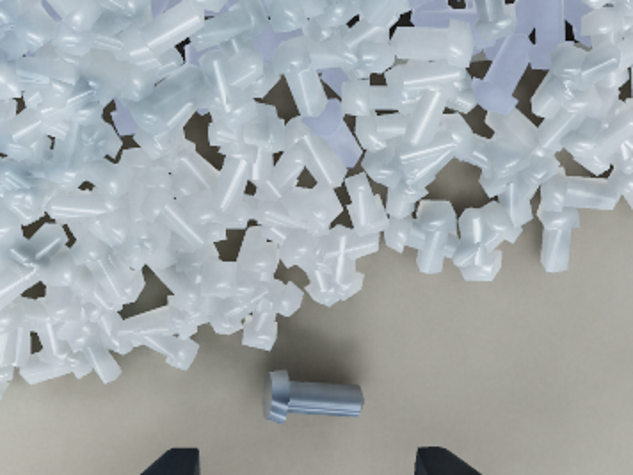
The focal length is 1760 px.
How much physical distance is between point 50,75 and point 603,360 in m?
0.066

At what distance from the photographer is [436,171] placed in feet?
0.552

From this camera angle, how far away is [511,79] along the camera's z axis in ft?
0.541

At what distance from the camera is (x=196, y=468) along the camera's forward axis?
6.28 inches

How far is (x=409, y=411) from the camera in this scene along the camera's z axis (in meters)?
0.186

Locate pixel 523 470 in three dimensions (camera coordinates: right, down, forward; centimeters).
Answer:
(2.2, 2.5, 19.0)

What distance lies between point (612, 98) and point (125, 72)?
0.149 ft

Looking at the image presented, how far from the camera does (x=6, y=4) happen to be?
15.3 centimetres

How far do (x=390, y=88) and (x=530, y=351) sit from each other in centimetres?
3.6

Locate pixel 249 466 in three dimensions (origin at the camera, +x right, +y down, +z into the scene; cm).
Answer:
(-0.7, 2.5, 18.9)

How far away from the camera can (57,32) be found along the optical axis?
15.3cm

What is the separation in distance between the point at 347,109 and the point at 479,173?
0.017 meters

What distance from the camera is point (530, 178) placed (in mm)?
167

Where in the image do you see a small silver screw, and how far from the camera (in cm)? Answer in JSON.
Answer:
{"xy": [294, 401], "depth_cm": 18.0}

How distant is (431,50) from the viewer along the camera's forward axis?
6.34 inches
